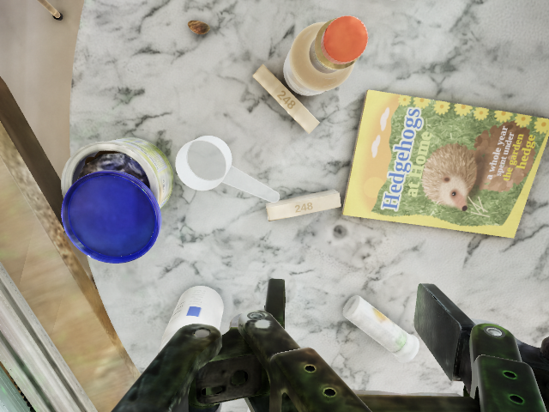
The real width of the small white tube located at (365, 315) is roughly 0.028 meters.
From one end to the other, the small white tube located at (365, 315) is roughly 0.077 meters.
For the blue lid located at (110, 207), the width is 0.088 meters.
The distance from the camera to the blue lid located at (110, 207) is 0.328 meters.
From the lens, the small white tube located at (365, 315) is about 0.401 meters away.
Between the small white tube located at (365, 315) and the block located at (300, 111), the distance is 0.228 meters.
